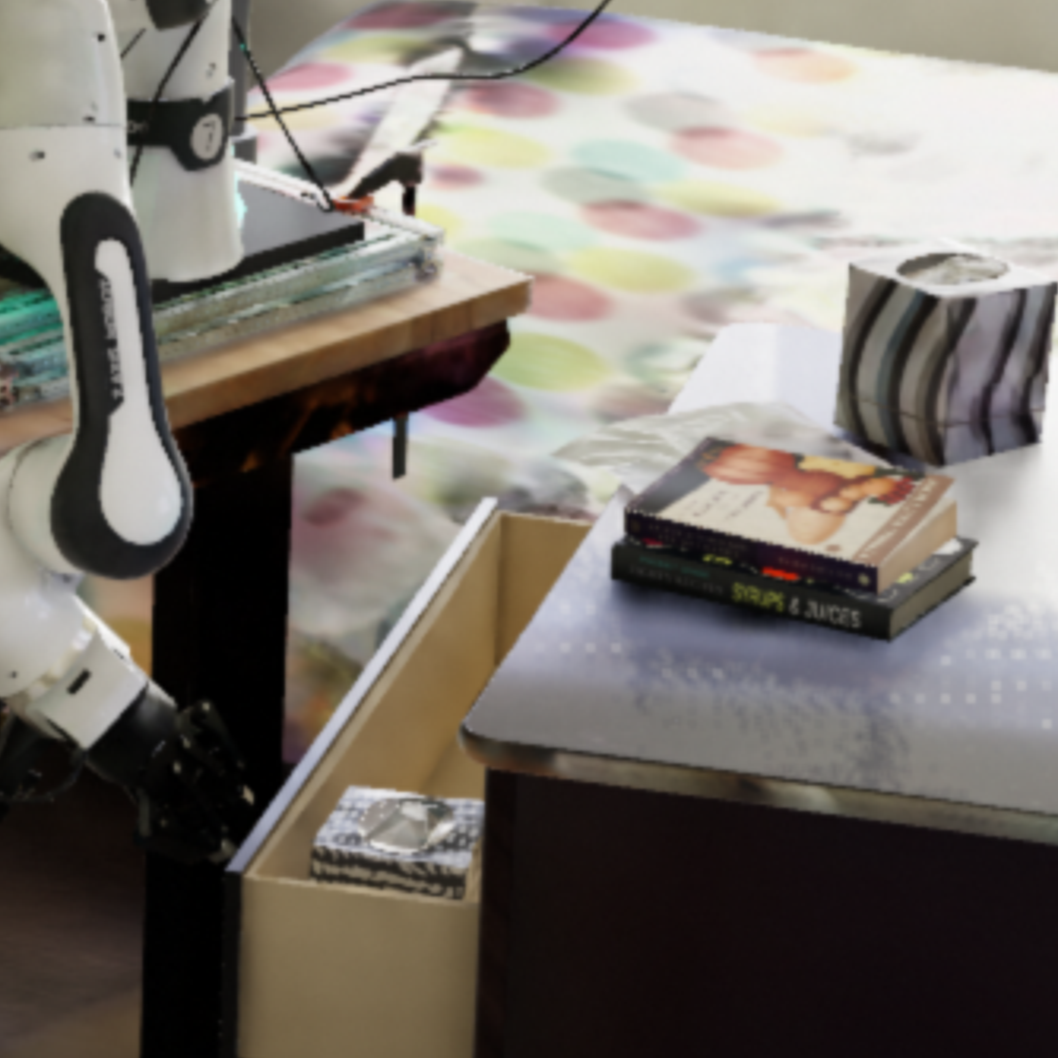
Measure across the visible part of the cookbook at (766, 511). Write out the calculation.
Actual size ≈ 22.1 cm
Opposite edges: (642, 491), (950, 541)
Size in the image = √((950 − 642)² + (541 − 491)²) = 312 px
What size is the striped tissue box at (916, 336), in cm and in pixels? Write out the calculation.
Actual size ≈ 15.8 cm
Opposite edges: (842, 329), (1051, 350)
Size in the image = √((1051 − 842)² + (350 − 329)²) = 210 px
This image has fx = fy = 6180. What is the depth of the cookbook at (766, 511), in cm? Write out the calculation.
Distance from the camera = focal length × actual size / size in the image = 6180 × 22.1 / 312 = 437.8 cm
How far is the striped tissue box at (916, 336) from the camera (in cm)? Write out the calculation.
Distance from the camera = focal length × actual size / size in the image = 6180 × 15.8 / 210 = 465.0 cm
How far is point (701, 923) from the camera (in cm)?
414.9
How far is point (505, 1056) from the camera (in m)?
4.22
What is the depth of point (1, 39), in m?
4.25
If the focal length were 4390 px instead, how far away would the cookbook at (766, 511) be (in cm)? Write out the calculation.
Distance from the camera = focal length × actual size / size in the image = 4390 × 22.1 / 312 = 311.0 cm
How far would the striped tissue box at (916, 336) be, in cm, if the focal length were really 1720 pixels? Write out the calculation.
Distance from the camera = focal length × actual size / size in the image = 1720 × 15.8 / 210 = 129.4 cm
